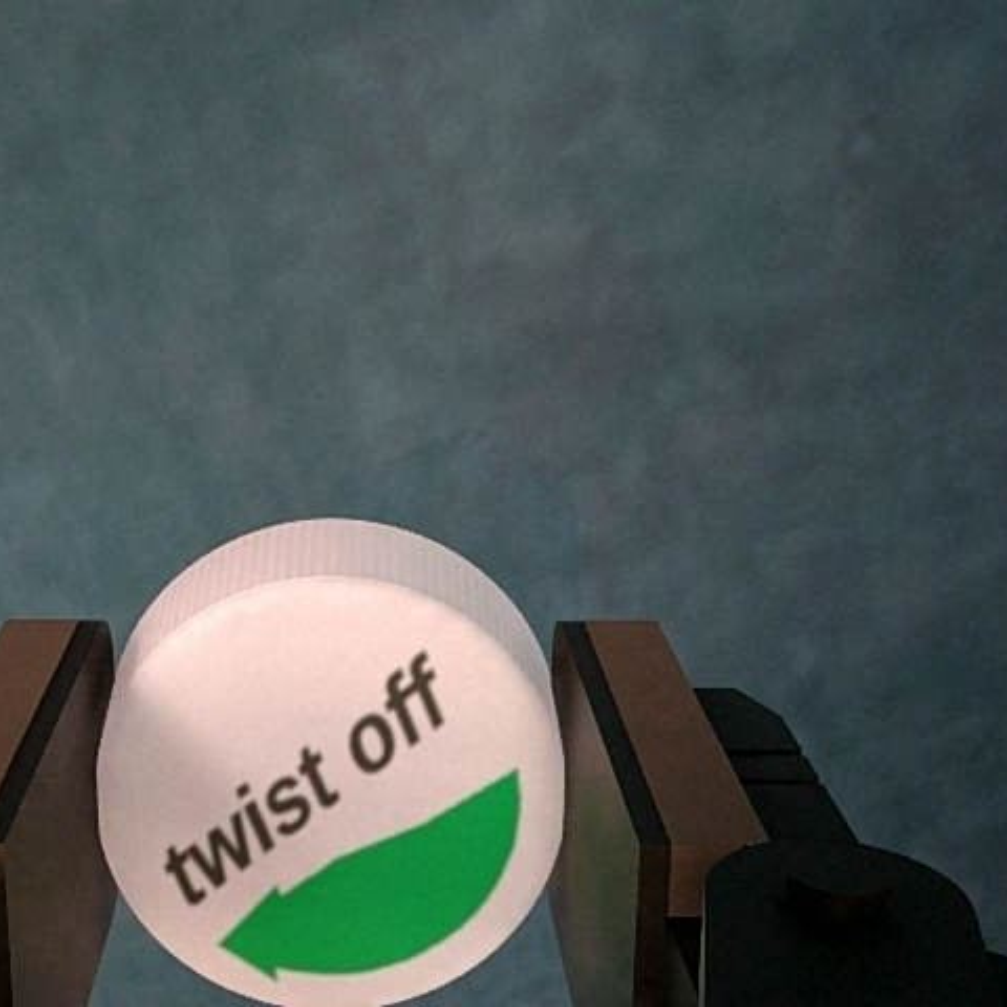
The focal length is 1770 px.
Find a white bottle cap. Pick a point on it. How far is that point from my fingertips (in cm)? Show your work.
Where the fingertips would meet: at (331, 785), depth ≈ 12.1 cm
White bottle cap: at (380, 743), depth ≈ 11.7 cm
Ahead = object depth - fingertip depth = 11.7 - 12.1 = -0.4 cm
Right of the fingertips ≈ 0.3 cm
Down from the fingertips ≈ -0.3 cm
Distance = √(ahead² + right² + down²) = √((-0.4)² + 0.3² + (-0.3)²) = 0.6 cm
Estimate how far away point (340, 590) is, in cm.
11.4
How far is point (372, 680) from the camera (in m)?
0.116
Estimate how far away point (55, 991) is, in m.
0.103
